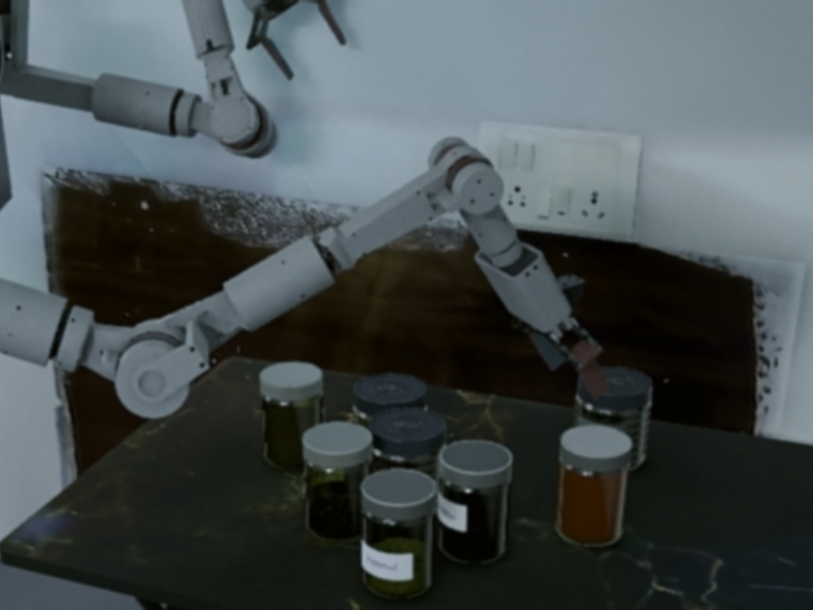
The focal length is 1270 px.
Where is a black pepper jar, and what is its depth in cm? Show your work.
Pixel: (464, 536)
Edge pixels: (438, 518), (509, 520)
Size in the image = √((509 − 438)² + (520 − 518)²) = 71 px
True size ≈ 7.6 cm
Distance = focal length × true size / size in the image = 1270 × 7.6 / 71 = 135.9 cm
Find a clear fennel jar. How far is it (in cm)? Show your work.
Pixel: (408, 550)
Edge pixels: (362, 553), (435, 553)
Size in the image = 435 − 362 = 73 px
True size ≈ 7.5 cm
Distance = focal length × true size / size in the image = 1270 × 7.5 / 73 = 130.5 cm
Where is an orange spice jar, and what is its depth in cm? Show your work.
Pixel: (583, 523)
Edge pixels: (556, 499), (626, 506)
Size in the image = √((626 − 556)² + (506 − 499)²) = 70 px
True size ≈ 7.6 cm
Distance = focal length × true size / size in the image = 1270 × 7.6 / 70 = 137.9 cm
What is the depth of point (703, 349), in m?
1.785
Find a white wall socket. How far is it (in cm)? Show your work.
Pixel: (597, 176)
Edge pixels: (553, 231), (563, 129)
Size in the image = √((563 − 553)² + (231 − 129)²) = 102 px
True size ≈ 14.2 cm
Distance = focal length × true size / size in the image = 1270 × 14.2 / 102 = 176.8 cm
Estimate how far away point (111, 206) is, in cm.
206.8
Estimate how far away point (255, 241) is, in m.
1.992
